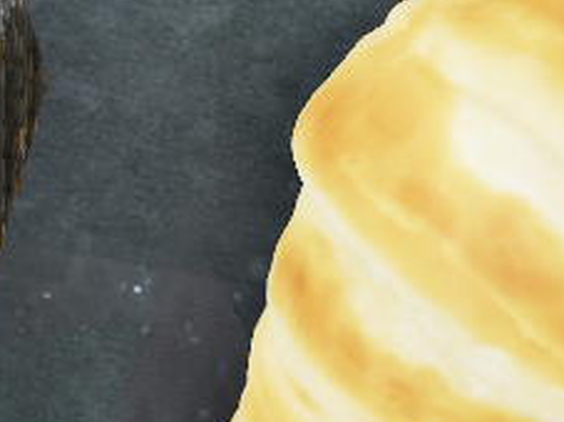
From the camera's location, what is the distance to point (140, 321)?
0.191m

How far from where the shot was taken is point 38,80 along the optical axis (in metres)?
0.123

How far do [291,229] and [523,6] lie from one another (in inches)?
1.89

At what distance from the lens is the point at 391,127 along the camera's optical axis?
14.6cm

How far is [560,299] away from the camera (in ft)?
0.440

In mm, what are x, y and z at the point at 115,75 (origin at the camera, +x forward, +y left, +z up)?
(183, 28, 22)

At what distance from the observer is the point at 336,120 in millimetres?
153

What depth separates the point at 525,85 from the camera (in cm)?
14.0

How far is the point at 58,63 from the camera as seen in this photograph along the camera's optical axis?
184 mm

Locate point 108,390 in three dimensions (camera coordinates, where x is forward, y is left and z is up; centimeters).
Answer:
(19.4, 3.0, -3.1)

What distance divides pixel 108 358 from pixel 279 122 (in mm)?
51

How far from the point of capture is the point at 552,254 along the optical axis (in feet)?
0.440

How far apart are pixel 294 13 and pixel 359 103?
0.033 meters

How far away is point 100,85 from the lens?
18.4 centimetres

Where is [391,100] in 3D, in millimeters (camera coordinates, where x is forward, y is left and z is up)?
(148, -15, 15)
